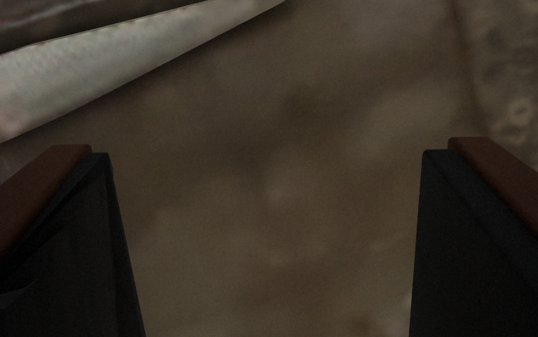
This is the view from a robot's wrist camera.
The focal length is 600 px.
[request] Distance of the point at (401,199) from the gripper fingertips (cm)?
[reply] 7.9 cm
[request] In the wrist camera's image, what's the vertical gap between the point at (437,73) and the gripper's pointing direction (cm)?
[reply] up by 0.6 cm
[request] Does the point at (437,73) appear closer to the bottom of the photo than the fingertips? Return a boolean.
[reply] false
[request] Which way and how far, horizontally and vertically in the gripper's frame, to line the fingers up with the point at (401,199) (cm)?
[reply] right by 3.1 cm and down by 2.3 cm
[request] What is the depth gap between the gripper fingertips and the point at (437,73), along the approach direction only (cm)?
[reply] 6.9 cm
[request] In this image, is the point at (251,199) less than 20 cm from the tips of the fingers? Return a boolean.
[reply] true
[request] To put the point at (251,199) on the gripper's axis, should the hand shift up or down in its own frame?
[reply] down
